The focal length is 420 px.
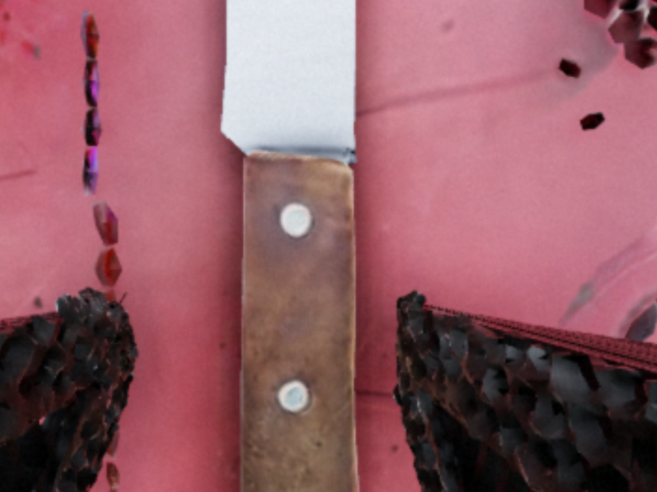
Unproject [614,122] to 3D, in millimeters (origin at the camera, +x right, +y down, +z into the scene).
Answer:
(64, -28, 106)

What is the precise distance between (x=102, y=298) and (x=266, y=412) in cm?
4.1

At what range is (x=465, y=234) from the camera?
0.103 m

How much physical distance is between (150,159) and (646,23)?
11.7cm

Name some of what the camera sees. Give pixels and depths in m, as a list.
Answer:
- kitchen knife (304, 318): 0.086 m

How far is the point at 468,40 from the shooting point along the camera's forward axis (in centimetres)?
10.3

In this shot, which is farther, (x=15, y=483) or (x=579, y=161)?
(x=579, y=161)

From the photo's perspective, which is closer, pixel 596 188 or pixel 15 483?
pixel 15 483

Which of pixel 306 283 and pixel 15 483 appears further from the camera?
pixel 306 283

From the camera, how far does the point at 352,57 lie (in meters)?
0.095

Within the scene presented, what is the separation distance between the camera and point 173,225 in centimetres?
9.7

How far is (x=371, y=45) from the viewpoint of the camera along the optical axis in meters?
0.101

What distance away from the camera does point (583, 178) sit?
4.14 inches

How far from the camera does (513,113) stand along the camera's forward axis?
104mm

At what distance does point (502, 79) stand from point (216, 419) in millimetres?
105

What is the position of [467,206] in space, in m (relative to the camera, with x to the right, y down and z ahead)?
(0.031, -0.009, 0.103)

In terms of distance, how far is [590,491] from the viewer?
0.103 feet

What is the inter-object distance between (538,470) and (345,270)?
0.178ft
